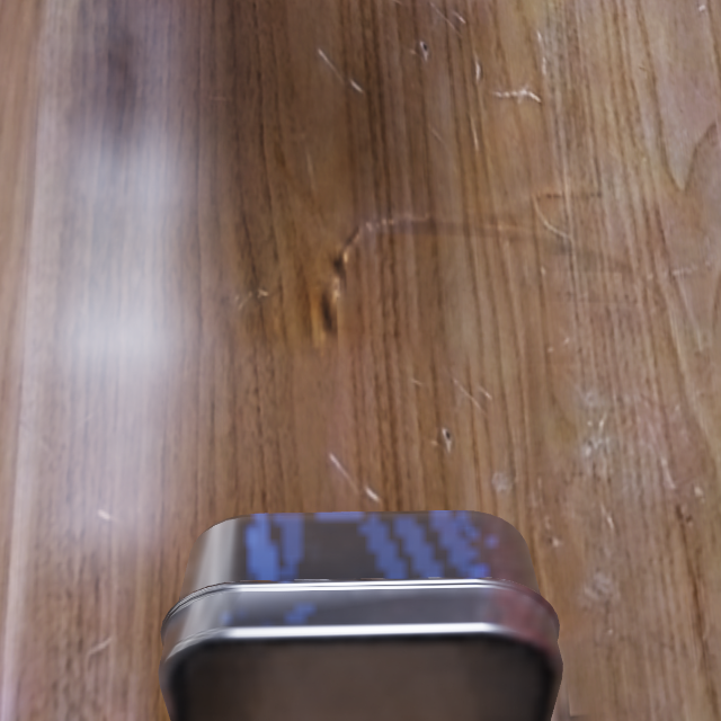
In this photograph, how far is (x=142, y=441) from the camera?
0.783 feet

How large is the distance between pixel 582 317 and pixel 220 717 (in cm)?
22.2

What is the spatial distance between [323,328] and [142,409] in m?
0.070

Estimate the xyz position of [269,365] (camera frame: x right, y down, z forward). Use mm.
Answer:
(-32, 2, 253)

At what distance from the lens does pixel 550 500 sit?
266mm

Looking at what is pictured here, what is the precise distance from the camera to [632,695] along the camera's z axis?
0.849ft

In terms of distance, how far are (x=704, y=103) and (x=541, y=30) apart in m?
0.082

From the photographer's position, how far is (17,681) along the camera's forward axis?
0.714 ft

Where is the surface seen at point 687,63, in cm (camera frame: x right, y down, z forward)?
(14.8, -13.4, 31.9)

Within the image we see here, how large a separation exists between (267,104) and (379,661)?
228 mm

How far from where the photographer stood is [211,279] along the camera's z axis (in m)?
0.254

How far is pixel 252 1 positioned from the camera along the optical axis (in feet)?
0.913

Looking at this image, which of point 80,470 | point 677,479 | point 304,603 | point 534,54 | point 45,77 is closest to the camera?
point 304,603

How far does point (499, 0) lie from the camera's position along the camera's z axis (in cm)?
30.3

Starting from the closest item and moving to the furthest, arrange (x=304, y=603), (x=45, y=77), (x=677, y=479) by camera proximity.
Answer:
(x=304, y=603) → (x=45, y=77) → (x=677, y=479)

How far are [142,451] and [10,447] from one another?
4.1cm

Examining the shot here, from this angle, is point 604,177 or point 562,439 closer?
point 562,439

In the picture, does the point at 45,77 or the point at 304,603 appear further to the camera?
the point at 45,77

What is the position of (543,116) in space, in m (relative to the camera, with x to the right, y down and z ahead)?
(0.077, -0.103, 0.297)

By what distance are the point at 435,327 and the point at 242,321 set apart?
0.073 meters

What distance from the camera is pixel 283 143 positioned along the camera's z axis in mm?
270

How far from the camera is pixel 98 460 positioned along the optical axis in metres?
0.235
